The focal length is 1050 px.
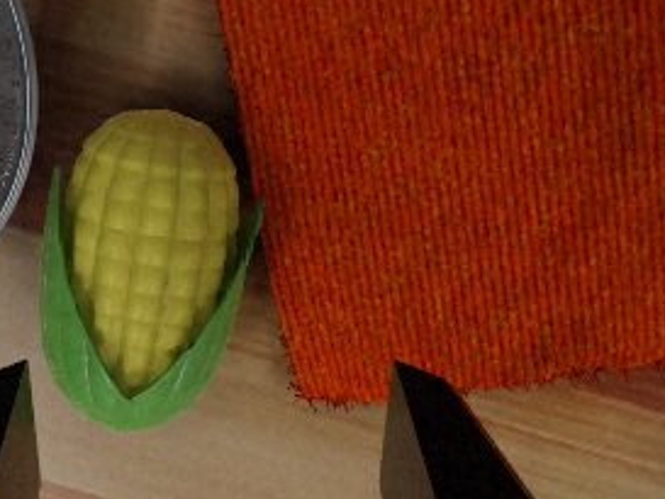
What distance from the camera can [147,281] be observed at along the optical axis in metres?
0.195

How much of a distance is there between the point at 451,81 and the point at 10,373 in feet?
0.333

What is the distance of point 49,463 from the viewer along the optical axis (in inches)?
9.90

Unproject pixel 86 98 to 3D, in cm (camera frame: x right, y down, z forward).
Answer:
(-5.3, -3.2, 22.2)

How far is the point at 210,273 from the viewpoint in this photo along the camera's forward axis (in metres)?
0.202

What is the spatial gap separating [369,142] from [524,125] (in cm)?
3.0

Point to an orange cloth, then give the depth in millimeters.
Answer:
(556, 127), 207 millimeters

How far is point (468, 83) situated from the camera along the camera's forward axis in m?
0.206

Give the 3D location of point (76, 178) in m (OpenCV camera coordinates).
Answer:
(-0.050, -0.014, 0.201)

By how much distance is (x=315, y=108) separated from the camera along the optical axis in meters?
0.209

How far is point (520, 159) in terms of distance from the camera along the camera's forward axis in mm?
210

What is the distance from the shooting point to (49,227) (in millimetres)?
203

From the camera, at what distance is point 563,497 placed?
0.807 ft
